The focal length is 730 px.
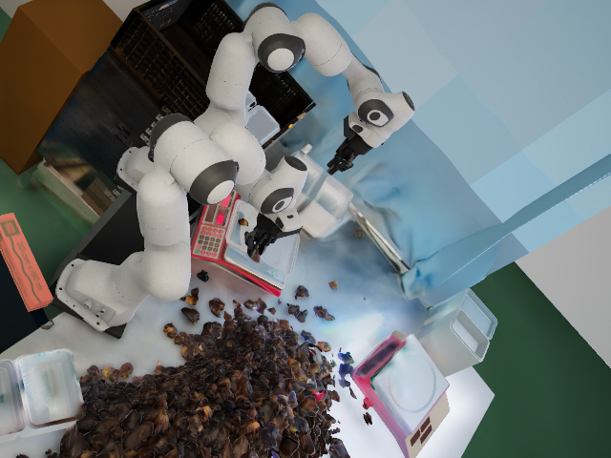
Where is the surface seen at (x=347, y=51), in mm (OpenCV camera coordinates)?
(113, -475, 1945)

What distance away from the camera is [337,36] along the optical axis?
6.252ft

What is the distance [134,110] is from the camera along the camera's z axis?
97.66 inches

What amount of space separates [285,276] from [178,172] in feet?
2.836

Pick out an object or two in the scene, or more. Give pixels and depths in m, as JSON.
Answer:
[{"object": "red package", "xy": [21, 272], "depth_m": 2.082}, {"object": "scale weighing pan", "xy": [410, 373], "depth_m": 2.423}]

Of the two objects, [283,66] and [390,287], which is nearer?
[283,66]

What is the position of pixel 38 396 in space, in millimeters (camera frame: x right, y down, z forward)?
(-607, 381, 1658)

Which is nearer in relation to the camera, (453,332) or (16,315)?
(16,315)

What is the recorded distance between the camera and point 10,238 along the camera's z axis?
2.109 metres

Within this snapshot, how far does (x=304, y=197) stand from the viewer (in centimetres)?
247.7

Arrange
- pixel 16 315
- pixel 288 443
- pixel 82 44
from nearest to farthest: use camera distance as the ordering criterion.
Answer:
pixel 288 443
pixel 16 315
pixel 82 44

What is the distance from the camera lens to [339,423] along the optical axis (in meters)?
2.285

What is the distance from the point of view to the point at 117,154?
103.62 inches

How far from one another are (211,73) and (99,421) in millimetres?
923

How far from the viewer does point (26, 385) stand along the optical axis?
165.9 cm

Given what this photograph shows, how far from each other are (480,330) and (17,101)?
1.885 m

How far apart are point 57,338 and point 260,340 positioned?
0.577 metres

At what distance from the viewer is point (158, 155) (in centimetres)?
151.1
